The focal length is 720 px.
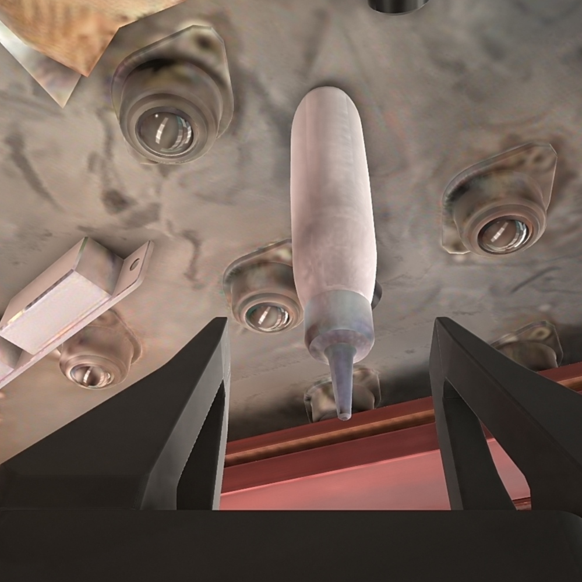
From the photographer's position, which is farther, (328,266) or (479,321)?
(479,321)

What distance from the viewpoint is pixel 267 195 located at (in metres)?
0.216

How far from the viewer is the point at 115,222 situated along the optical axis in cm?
22.4

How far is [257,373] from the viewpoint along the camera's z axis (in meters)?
0.286

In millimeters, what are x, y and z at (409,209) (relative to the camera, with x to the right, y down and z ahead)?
(36, -25, 220)

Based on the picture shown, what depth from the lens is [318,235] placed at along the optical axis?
0.155 metres

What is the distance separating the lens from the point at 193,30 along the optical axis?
0.174 m

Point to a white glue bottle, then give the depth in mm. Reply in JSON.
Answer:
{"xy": [347, 321], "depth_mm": 150}

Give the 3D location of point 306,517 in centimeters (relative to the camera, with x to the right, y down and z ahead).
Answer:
(0.2, 2.5, 7.9)

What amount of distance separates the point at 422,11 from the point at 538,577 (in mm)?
138

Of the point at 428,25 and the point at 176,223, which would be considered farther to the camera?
the point at 176,223

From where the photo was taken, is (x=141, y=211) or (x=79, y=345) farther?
(x=79, y=345)

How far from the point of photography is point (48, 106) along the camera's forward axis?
192 mm

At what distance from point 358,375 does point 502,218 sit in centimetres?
10.4

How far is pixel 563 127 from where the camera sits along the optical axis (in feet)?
0.648

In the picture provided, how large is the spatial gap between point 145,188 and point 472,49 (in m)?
0.099

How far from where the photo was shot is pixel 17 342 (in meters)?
0.243

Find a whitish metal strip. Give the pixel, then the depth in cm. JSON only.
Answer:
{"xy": [57, 310], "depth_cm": 23.0}

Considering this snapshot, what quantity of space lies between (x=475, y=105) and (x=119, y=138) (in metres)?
0.097
